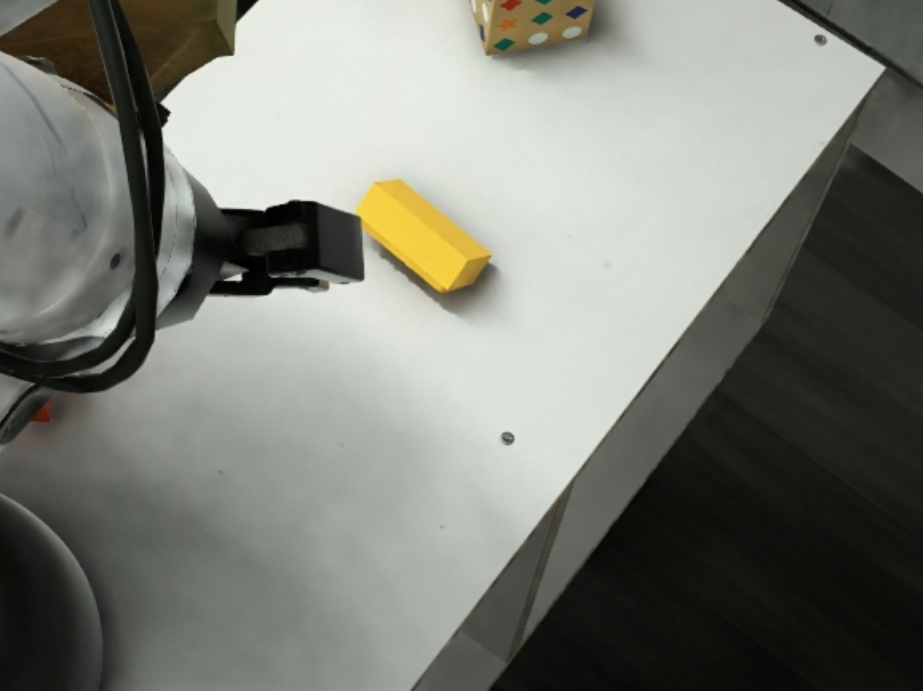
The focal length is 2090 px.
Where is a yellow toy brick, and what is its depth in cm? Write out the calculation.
Pixel: (390, 221)
Opposite edges: (367, 192), (474, 279)
Size in the image = √((474 - 367)² + (279 - 192)²) = 138 px
Real size ≈ 7.0 cm
Distance = focal length · real size / size in the image = 2090 · 7.0 / 138 = 106.0 cm
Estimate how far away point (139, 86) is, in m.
0.607
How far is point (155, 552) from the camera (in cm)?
99.6
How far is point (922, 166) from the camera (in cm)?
208.1
